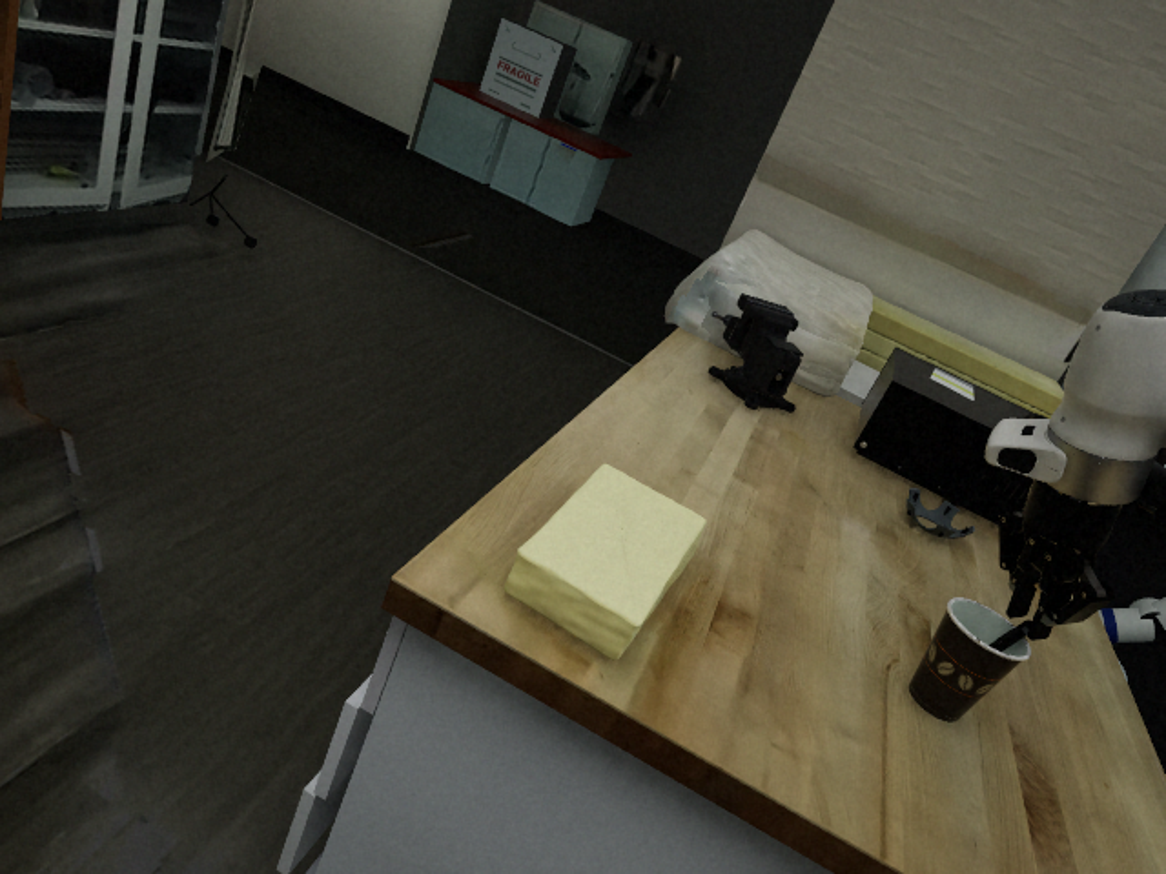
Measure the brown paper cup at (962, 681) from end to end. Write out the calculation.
True span ≈ 12.7 cm
Opposite edges: (943, 720), (996, 613)
Span in pixels = sqrt((996 - 943)^2 + (720 - 613)^2) = 119 px
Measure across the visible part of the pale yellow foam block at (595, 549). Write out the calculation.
True span ≈ 13.5 cm
Opposite edges: (548, 519), (664, 593)
Span in pixels = sqrt((664 - 548)^2 + (593 - 519)^2) = 138 px
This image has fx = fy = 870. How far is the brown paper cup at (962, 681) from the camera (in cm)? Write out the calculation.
Depth = focal length * true span / span in pixels = 870 * 12.7 / 119 = 92.8 cm
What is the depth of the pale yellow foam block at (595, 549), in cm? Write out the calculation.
Depth = focal length * true span / span in pixels = 870 * 13.5 / 138 = 85.1 cm
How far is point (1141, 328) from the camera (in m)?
0.69
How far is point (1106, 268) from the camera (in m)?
2.02
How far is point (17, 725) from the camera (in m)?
1.49
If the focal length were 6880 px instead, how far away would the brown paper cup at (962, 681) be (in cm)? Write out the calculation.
Depth = focal length * true span / span in pixels = 6880 * 12.7 / 119 = 734.3 cm
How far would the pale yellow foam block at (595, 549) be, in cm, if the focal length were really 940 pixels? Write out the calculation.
Depth = focal length * true span / span in pixels = 940 * 13.5 / 138 = 92.0 cm
